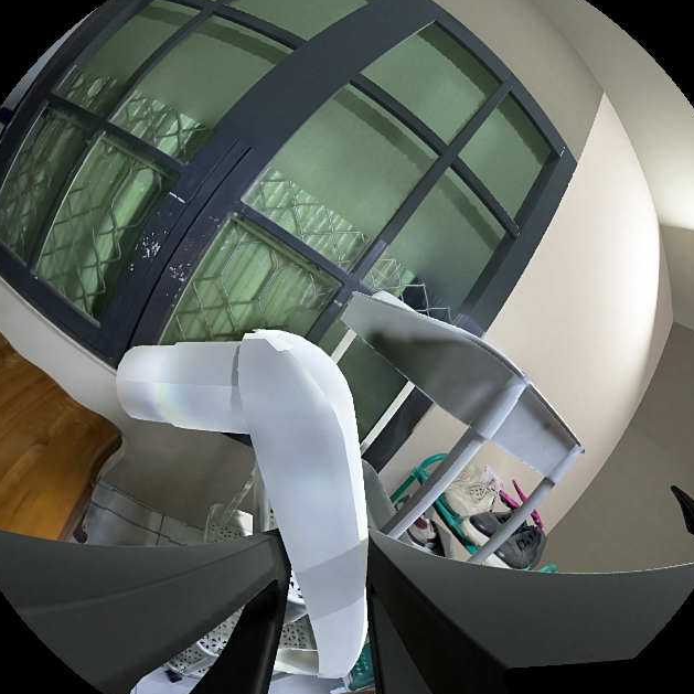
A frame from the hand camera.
<question>Depth estimate for the beige sneaker at pixel (480, 500), please. Reply in plain English.</question>
<answer>The camera sees the beige sneaker at pixel (480, 500) at a depth of 27.2 inches.</answer>
<question>I need the actual distance from the white plastic handle at pixel (322, 473) to the white plastic storage cart at pixel (506, 390), not the on-screen one. Reply in plain English.</question>
<answer>The Euclidean distance from the white plastic handle at pixel (322, 473) to the white plastic storage cart at pixel (506, 390) measures 7.1 inches.</answer>
<question>From this vantage point, how far off is the white plastic storage cart at pixel (506, 390)? Reply in plain English.</question>
<answer>The camera sees the white plastic storage cart at pixel (506, 390) at a depth of 7.1 inches.</answer>
<question>Of point (436, 328) and the white plastic handle at pixel (322, 473), which sits deeper in the scene? Reply in plain English.</question>
<answer>Checking point (436, 328) against the white plastic handle at pixel (322, 473), the farther from the camera turns out to be point (436, 328).</answer>
<question>Quick one: depth of point (454, 339)? Reply in plain English.</question>
<answer>From the lens, point (454, 339) is about 8.0 inches away.</answer>
<question>What depth would a depth sensor at the camera report for point (532, 545)? Reply in plain English.</question>
<answer>Point (532, 545) is at a depth of 19.9 inches.</answer>
